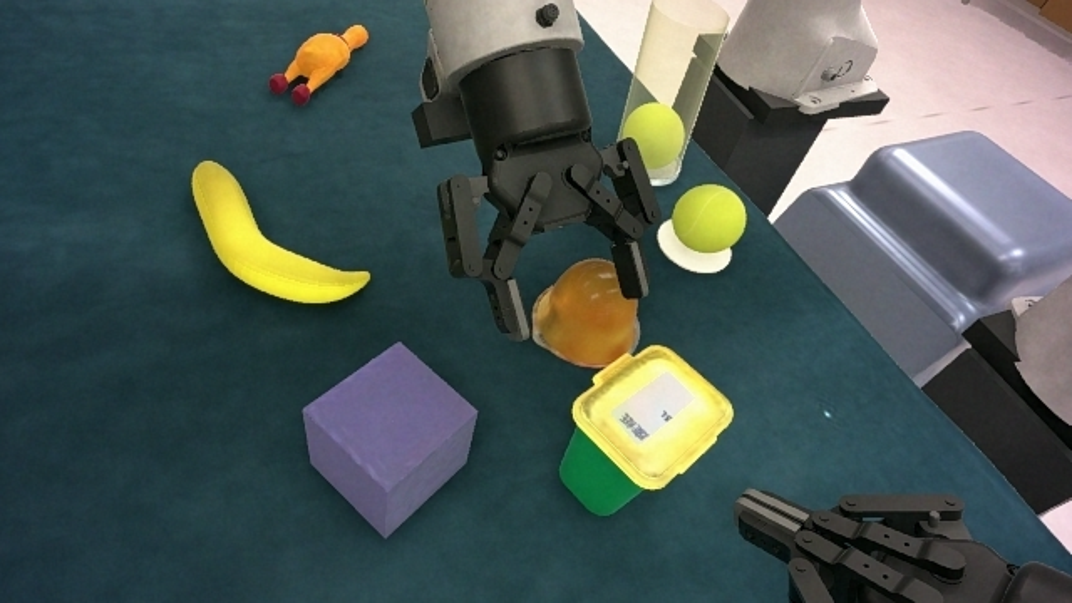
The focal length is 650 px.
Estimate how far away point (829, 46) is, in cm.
74.8
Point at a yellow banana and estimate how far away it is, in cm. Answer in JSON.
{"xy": [223, 220], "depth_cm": 48.3}
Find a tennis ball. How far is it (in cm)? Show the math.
Position in the image: (704, 215)
Edge pixels: (683, 244), (735, 192)
Size in pixels = √((735 − 683)² + (244 − 192)²) = 74 px
Real size ≈ 6.3 cm
Distance from the camera = focal length × real size ÷ size in pixels = 650 × 6.3 ÷ 74 = 55.3 cm
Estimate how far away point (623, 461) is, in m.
0.365
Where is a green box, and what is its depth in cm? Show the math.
Position in the image: (633, 417)
Edge pixels: (571, 492), (693, 370)
Size in pixels = √((693 − 571)² + (492 − 370)²) = 173 px
Real size ≈ 11.2 cm
Distance from the camera = focal length × real size ÷ size in pixels = 650 × 11.2 ÷ 173 = 42.1 cm
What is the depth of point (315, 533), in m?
0.384
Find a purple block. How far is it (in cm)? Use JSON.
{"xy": [377, 468], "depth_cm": 34.8}
